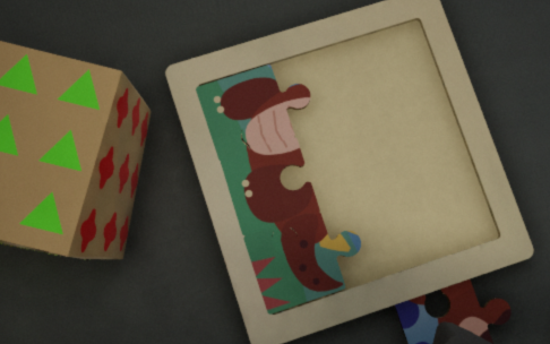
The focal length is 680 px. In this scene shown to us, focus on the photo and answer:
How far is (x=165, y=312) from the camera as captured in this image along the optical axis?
0.808 feet

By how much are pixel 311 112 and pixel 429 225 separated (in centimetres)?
6.1

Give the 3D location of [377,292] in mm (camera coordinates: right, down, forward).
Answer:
(37, 44, 243)

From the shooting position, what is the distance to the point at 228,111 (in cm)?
25.3

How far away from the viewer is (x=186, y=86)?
25.5 centimetres

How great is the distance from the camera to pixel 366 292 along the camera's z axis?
0.242 meters

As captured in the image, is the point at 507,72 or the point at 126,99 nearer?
the point at 126,99

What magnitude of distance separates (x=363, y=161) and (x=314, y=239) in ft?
0.116

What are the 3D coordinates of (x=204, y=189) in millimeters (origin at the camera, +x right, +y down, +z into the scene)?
(-26, 6, 248)

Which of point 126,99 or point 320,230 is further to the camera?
point 320,230

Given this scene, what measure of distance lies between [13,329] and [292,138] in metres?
0.122

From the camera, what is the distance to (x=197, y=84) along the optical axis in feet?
0.836

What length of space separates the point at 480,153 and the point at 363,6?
0.241ft

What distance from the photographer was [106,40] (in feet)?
0.864

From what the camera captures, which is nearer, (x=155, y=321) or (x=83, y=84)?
(x=83, y=84)

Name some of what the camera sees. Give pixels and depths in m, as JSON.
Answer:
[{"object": "wooden puzzle board", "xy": [428, 209], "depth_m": 0.250}, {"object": "cube", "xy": [19, 165], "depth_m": 0.198}]

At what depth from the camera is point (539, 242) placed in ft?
0.827

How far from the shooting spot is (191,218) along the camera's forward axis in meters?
0.252
